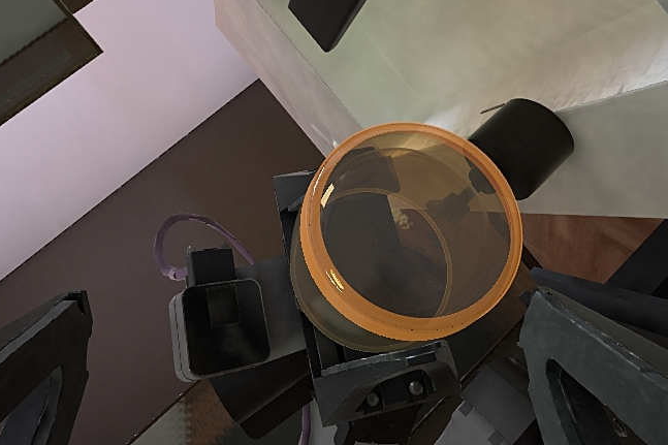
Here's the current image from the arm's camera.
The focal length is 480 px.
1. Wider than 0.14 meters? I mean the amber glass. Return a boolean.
false
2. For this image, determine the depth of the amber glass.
approx. 0.136 meters
